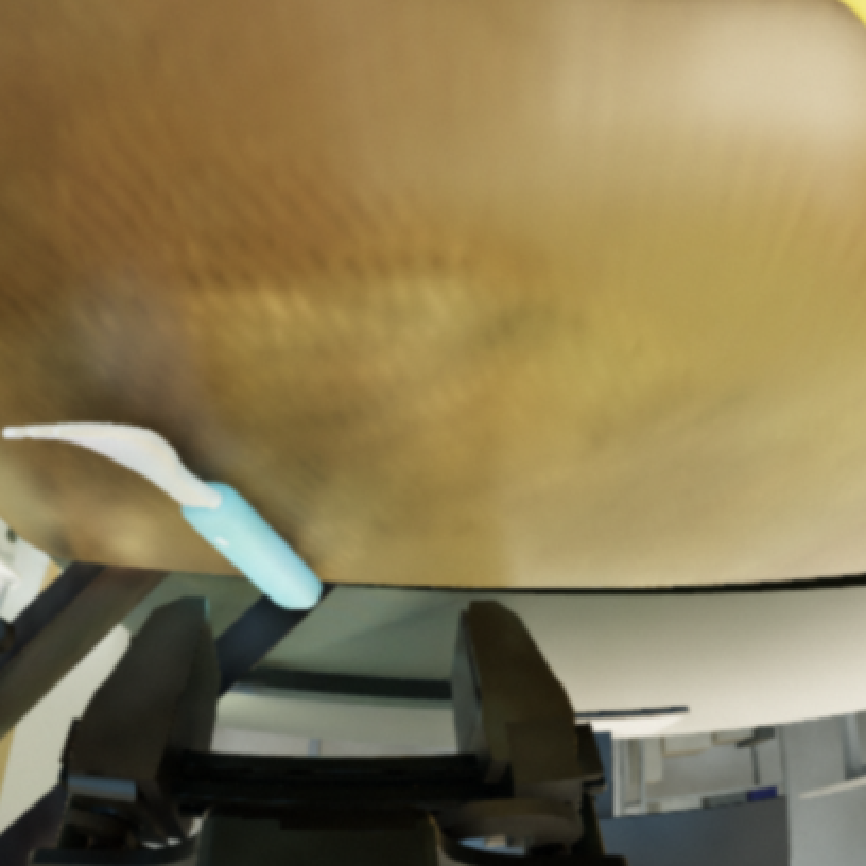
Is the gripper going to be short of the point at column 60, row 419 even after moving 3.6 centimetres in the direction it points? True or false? false
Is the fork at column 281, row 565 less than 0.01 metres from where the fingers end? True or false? false
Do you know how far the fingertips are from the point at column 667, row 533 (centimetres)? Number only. 8.5
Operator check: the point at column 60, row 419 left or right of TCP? left
